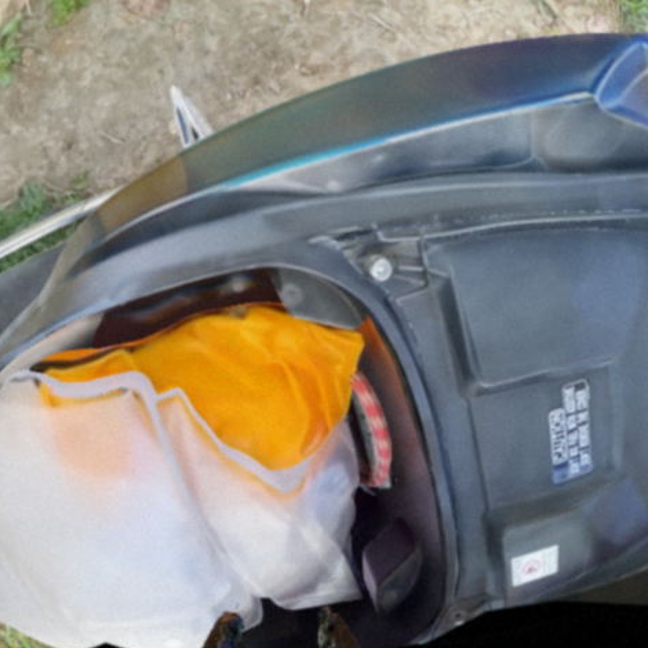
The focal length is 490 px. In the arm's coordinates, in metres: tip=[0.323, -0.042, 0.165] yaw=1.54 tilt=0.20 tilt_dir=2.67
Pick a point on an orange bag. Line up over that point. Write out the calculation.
Orange bag: at (295, 379)
Going straight down, the gripper lands at: (246, 388)
Gap right in the picture ≈ 0.030 m
Gap up in the picture ≈ 0.005 m
Picture right, in the arm's axes = (cos(yaw), sin(yaw)) = (cos(1.54), sin(1.54)) = (0.031, 1.000)
Picture up, in the arm's axes = (-sin(yaw), cos(yaw)) = (-1.000, 0.031)
Move = gap right × picture right + gap up × picture up = 0.030 × (0.031, 1.000) + 0.005 × (-1.000, 0.031) = (-0.004, 0.030) m
New position = tip + move = (0.323, -0.042) + (-0.004, 0.030) = (0.319, -0.012) m
Length of the move = √((-0.004)² + 0.030²) = 0.030 m
Lined up before the move (within 0.02 m)? 0.030 ≥ 0.02, so no
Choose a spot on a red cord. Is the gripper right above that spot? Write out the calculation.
Red cord: at (361, 392)
Going straight down, the gripper lands at: (246, 388)
Gap right in the picture ≈ 0.072 m
Gap up in the picture ≈ -0.005 m
Picture right, in the arm's axes = (cos(yaw), sin(yaw)) = (cos(1.54), sin(1.54)) = (0.031, 1.000)
Picture up, in the arm's axes = (-sin(yaw), cos(yaw)) = (-1.000, 0.031)
Move = gap right × picture right + gap up × picture up = 0.072 × (0.031, 1.000) + (-0.005) × (-1.000, 0.031) = (0.007, 0.072) m
New position = tip + move = (0.323, -0.042) + (0.007, 0.072) = (0.330, 0.030) m
Length of the move = √(0.007² + 0.072²) = 0.072 m
Lined up (within 0.02 m)? 0.072 ≥ 0.02, so no
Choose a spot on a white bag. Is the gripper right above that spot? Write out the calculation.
White bag: at (55, 473)
Going straight down, the gripper lands at: (246, 388)
Gap right in the picture ≈ -0.111 m
Gap up in the picture ≈ -0.039 m
Picture right, in the arm's axes = (cos(yaw), sin(yaw)) = (cos(1.54), sin(1.54)) = (0.031, 1.000)
Picture up, in the arm's axes = (-sin(yaw), cos(yaw)) = (-1.000, 0.031)
Move = gap right × picture right + gap up × picture up = -0.111 × (0.031, 1.000) + (-0.039) × (-1.000, 0.031) = (0.036, -0.112) m
New position = tip + move = (0.323, -0.042) + (0.036, -0.112) = (0.359, -0.154) m
Length of the move = √(0.036² + (-0.112)²) = 0.118 m
Lined up (within 0.02 m)? 0.118 ≥ 0.02, so no
